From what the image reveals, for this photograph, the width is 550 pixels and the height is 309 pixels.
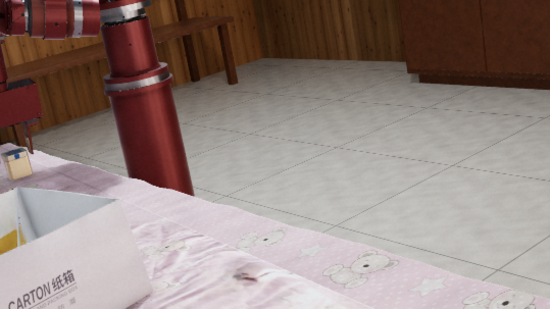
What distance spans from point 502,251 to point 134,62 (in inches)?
46.19

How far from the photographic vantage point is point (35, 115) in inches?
60.66

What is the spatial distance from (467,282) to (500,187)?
5.899ft

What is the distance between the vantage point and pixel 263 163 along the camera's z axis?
324.7cm

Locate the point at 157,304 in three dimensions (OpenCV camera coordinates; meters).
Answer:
(-0.139, 0.178, 0.901)

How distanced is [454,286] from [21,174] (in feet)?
3.347

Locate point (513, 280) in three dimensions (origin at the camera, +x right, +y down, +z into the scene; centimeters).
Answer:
(59.7, 31.7, 195.8)

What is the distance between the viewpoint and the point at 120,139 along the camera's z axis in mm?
1572

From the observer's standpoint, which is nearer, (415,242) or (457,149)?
(415,242)

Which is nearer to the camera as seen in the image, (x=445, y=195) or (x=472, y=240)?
(x=472, y=240)

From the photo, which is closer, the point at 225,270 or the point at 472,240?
the point at 225,270

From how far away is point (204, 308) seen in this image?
870mm

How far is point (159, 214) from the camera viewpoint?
3.959ft

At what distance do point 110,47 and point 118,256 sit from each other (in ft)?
2.344

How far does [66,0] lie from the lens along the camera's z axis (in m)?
1.205

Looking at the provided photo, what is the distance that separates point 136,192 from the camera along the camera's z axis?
134.5cm

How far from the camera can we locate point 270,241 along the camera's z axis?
3.401 ft
